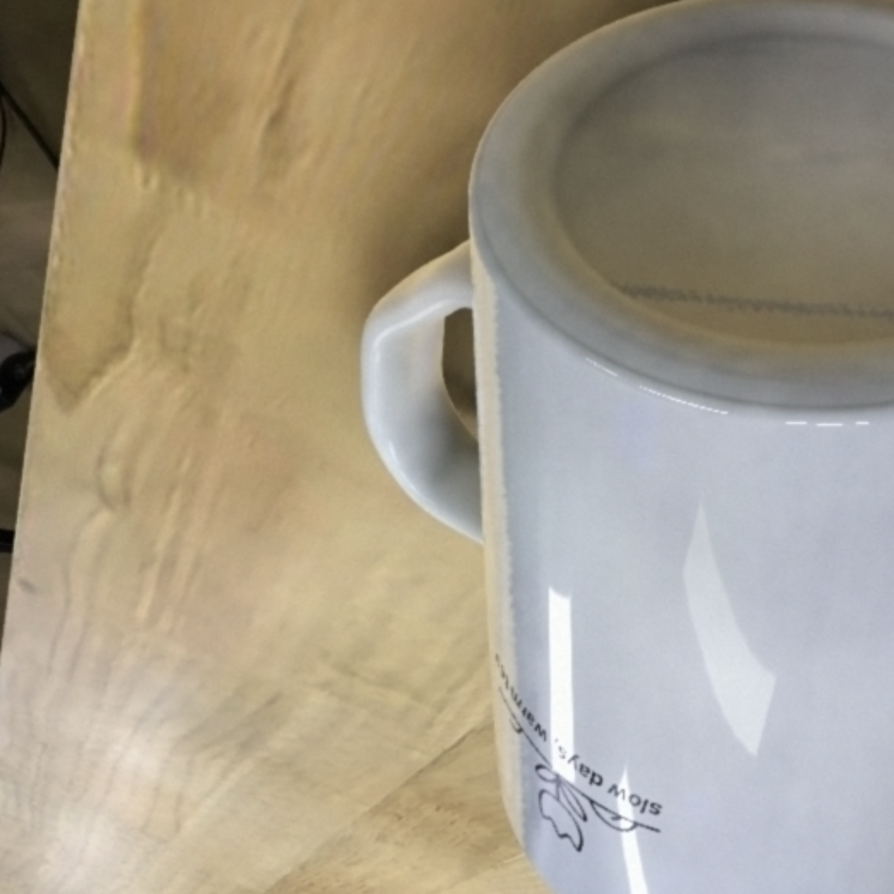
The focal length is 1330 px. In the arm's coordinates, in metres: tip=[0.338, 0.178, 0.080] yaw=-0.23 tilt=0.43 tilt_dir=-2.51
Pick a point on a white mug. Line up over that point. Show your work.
White mug: pixel (805, 671)
Where the gripper would land: (736, 524)
Offset right in the image ≈ 0.010 m
Offset up in the image ≈ -0.022 m
Image right, in the arm's axes = (cos(yaw), sin(yaw)) = (cos(-0.23), sin(-0.23)) = (0.974, -0.228)
Image up, in the arm's axes = (-sin(yaw), cos(yaw)) = (0.228, 0.974)
Move = offset right * image right + offset up * image up = 0.010 * (0.974, -0.228) + (-0.022) * (0.228, 0.974) = (0.005, -0.024) m
Goal = tip + move = (0.338, 0.178) + (0.005, -0.024) = (0.343, 0.154) m
Distance to move = sqrt(0.005^2 + (-0.024)^2) = 0.025 m
Lined up to begin with (within 0.02 m)? 0.025 >= 0.02, so no
